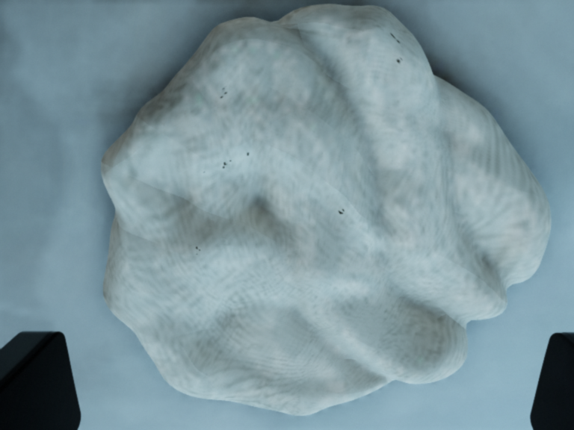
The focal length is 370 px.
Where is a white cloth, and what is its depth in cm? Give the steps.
Location: (293, 234)
Endpoints: (159, 372), (451, 85)
Apparent size = √((451 − 159)² + (372 − 85)²) = 409 px
Physical size ≈ 15.2 cm
Distance from the camera = focal length × physical size / apparent size = 370 × 15.2 / 409 = 13.8 cm
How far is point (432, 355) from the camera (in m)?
0.147
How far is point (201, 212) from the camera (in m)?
0.130
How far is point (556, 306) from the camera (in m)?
0.180
